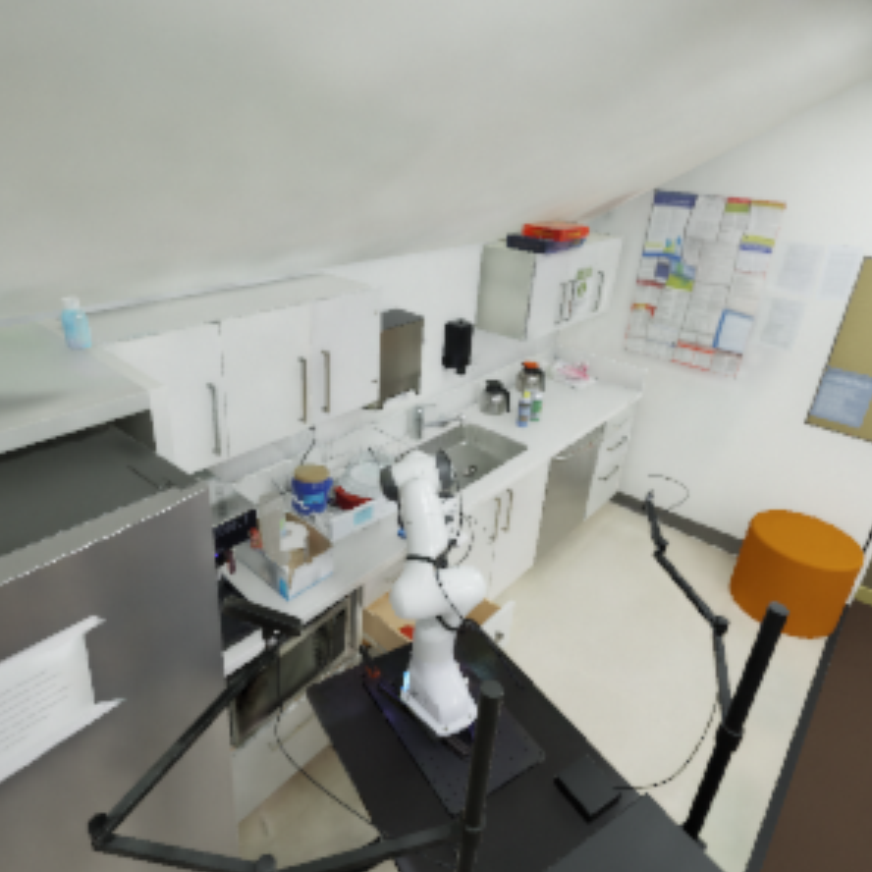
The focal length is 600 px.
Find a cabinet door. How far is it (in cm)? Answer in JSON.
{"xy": [340, 340], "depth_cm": 214.9}
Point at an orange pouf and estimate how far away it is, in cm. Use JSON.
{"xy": [793, 570], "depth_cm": 299.7}
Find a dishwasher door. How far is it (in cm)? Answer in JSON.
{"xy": [564, 466], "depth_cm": 327.1}
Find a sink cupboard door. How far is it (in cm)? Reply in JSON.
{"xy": [519, 555], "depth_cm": 323.1}
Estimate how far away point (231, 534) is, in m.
1.72
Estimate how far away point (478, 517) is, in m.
2.74
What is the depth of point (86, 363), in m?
1.42
